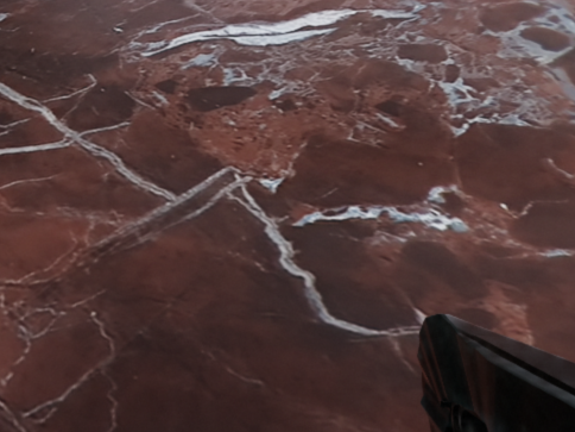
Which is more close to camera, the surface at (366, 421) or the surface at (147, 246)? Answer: The surface at (366, 421)
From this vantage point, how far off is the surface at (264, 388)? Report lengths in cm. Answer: 17.7 cm
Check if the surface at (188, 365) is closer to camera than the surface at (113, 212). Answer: Yes
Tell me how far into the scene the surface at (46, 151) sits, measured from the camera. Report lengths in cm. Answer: 23.0 cm
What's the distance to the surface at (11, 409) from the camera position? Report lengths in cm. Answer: 16.9 cm
